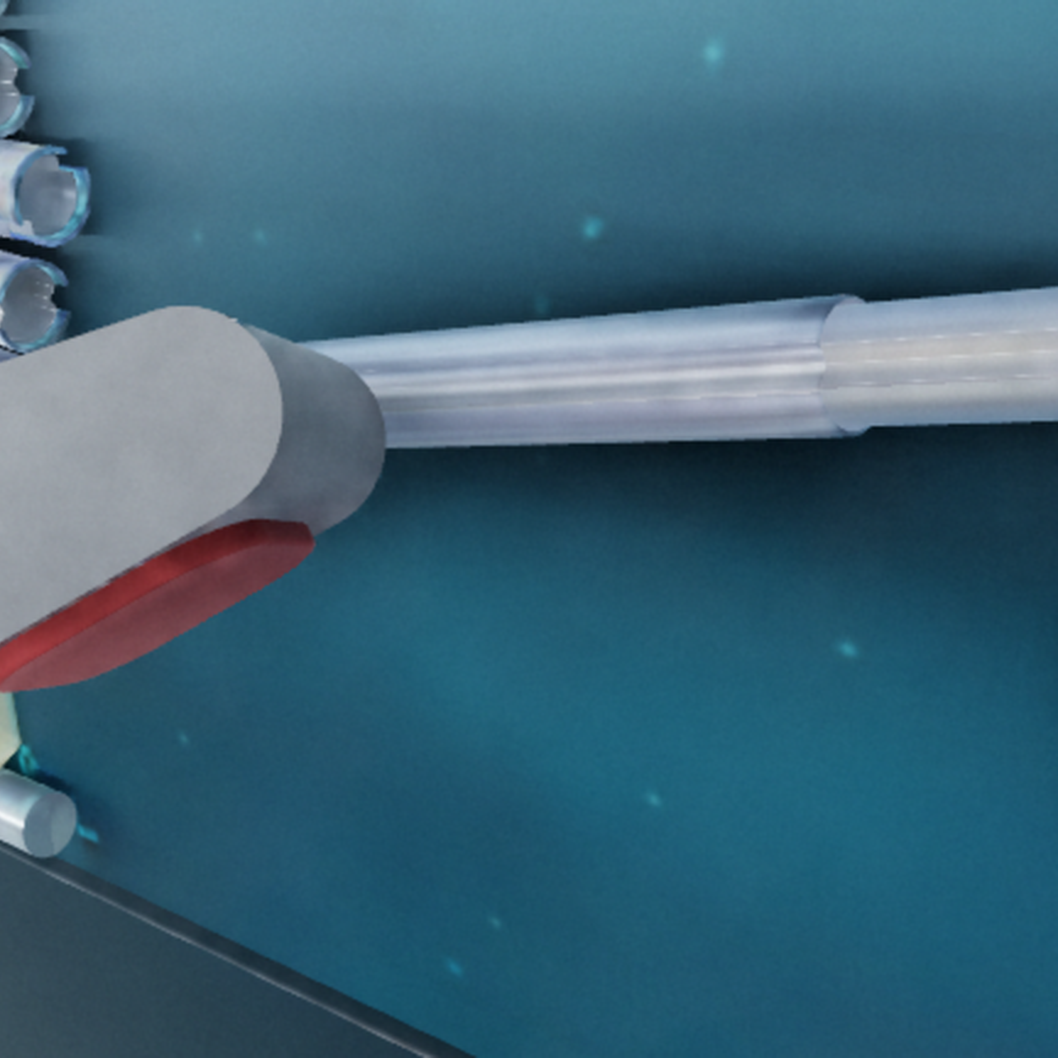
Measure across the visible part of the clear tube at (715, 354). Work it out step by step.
Physical span ≈ 1.2 cm
Edge pixels: (712, 306), (721, 440)
Apparent span = √((721 − 712)² + (440 − 306)²) = 134 px
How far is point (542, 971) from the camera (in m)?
0.215
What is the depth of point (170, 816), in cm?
26.0
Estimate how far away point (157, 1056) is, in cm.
154.9
